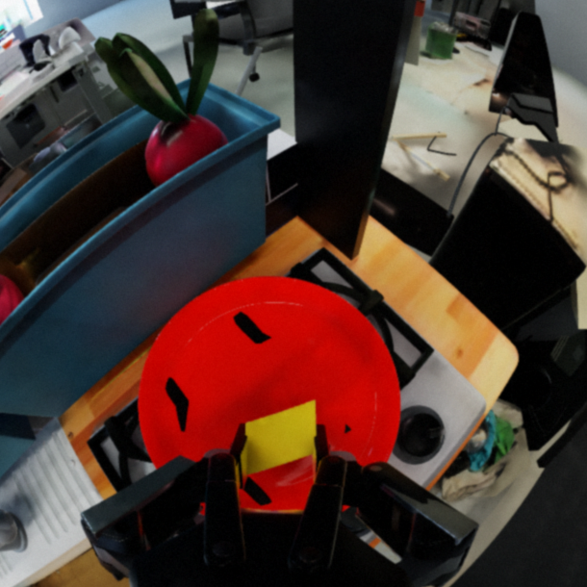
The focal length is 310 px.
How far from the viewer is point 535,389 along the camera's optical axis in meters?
0.608

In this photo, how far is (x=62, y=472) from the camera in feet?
0.688

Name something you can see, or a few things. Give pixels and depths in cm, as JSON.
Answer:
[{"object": "yellow block", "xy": [288, 425], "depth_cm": 15.0}, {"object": "radish plant", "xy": [144, 74], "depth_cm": 9.0}, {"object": "stove knob", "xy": [418, 440], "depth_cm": 20.2}]

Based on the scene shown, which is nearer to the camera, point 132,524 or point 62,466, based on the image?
point 132,524

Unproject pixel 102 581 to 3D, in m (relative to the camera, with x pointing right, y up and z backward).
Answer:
(-0.249, -0.372, -0.219)

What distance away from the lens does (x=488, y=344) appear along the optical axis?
0.260m

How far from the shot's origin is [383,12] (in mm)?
104

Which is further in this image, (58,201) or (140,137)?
(140,137)

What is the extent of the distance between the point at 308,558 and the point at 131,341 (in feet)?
0.620

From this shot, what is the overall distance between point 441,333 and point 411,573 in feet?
0.766

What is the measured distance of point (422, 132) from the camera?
1257 mm

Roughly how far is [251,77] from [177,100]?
5.760 feet

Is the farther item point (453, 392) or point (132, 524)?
point (453, 392)

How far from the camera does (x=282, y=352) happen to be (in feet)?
0.740

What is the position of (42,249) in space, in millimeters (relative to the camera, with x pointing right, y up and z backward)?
(-154, 26, -145)

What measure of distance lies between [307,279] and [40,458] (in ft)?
1.088

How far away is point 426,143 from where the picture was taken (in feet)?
3.992

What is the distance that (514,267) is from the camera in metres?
0.450
